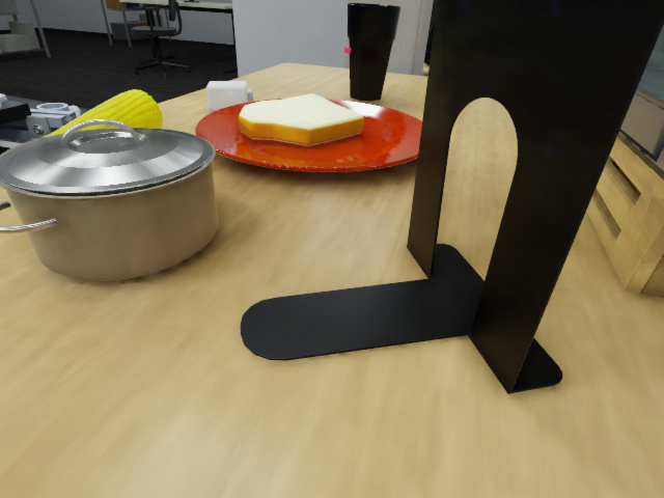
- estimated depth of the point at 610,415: 17.1 centimetres
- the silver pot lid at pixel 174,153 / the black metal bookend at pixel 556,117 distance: 19.9 centimetres
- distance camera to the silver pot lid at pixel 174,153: 24.0 centimetres
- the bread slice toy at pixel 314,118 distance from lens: 43.4 centimetres
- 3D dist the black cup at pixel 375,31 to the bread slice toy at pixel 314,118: 23.3 centimetres
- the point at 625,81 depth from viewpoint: 10.9 centimetres
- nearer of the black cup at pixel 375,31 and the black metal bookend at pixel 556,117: the black metal bookend
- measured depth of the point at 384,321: 21.1 centimetres
